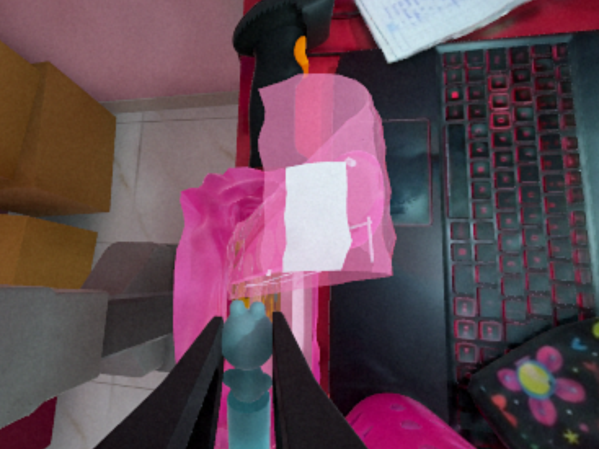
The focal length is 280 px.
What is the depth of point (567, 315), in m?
0.225
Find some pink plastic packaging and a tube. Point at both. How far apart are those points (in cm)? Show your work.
Pink plastic packaging: at (340, 231), depth ≈ 8.1 cm
Tube: at (242, 426), depth ≈ 9.3 cm
Offset across the image ≈ 7.1 cm
Depth offset = 9.3 − 8.1 = 1.2 cm
Total distance = √(offset across the image² + depth offset²) = √(7.1² + 1.2²) = 7.2 cm
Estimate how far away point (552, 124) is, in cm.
24.6
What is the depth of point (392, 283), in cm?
25.1
